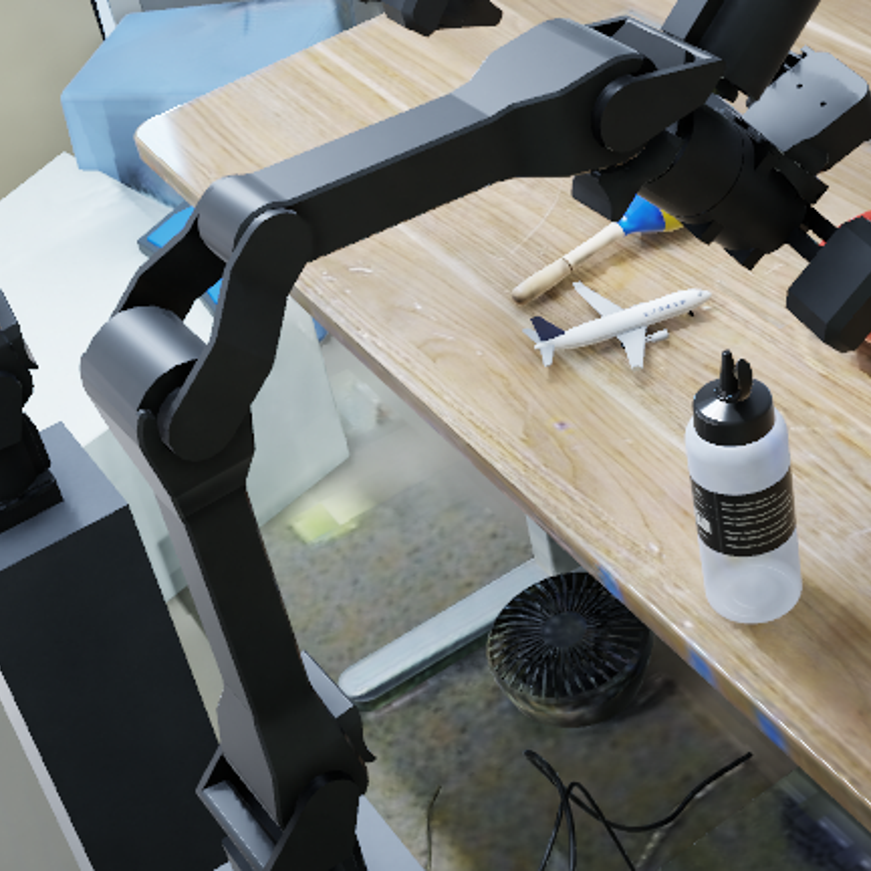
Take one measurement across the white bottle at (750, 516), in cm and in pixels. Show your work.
True size ≈ 6.1 cm
Edge pixels: (695, 524), (796, 511)
Apparent size = √((796 - 695)² + (524 - 511)²) = 102 px
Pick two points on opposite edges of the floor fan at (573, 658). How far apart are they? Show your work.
True size ≈ 20.4 cm
Edge pixels: (512, 597), (624, 709)
Apparent size = √((624 - 512)² + (709 - 597)²) = 158 px
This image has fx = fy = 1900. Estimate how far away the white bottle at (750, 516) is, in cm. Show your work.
Distance = focal length × true size / apparent size = 1900 × 6.1 / 102 = 113.6 cm
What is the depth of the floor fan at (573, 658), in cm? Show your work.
Distance = focal length × true size / apparent size = 1900 × 20.4 / 158 = 245.3 cm
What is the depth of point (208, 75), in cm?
291.1
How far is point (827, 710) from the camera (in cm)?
114.4
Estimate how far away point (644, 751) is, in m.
2.28
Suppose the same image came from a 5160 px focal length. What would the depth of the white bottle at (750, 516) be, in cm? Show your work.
Distance = focal length × true size / apparent size = 5160 × 6.1 / 102 = 308.6 cm
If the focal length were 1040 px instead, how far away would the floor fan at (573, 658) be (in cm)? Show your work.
Distance = focal length × true size / apparent size = 1040 × 20.4 / 158 = 134.3 cm
